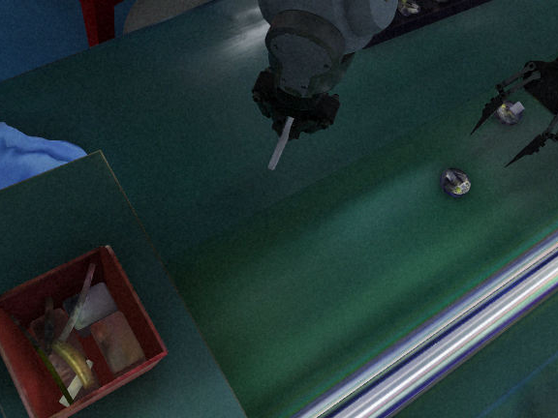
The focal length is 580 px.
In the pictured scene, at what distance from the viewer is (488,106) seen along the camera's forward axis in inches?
30.52

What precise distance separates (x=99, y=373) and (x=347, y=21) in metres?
0.368

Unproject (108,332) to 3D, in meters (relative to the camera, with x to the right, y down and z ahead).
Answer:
(-0.145, 0.105, 0.493)

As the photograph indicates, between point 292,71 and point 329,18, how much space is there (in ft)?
0.190

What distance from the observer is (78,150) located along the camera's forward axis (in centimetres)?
70.5

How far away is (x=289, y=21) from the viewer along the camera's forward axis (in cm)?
39.7

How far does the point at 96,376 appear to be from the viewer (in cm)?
50.4

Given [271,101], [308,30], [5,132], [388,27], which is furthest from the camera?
[388,27]

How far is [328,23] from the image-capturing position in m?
0.398

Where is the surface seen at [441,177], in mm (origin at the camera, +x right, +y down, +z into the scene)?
(226, -44, 806)

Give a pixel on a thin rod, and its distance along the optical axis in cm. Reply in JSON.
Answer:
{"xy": [62, 338], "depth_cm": 49.1}

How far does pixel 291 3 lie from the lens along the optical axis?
401mm

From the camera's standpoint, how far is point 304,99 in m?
0.562

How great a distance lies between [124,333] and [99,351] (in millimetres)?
52

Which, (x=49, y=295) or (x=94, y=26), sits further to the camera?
(x=94, y=26)

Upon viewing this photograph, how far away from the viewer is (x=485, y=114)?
2.551 feet

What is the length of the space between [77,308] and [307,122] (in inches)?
11.71

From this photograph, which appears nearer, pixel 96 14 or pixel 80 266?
pixel 80 266

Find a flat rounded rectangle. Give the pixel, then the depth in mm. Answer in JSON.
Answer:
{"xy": [114, 337], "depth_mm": 493}
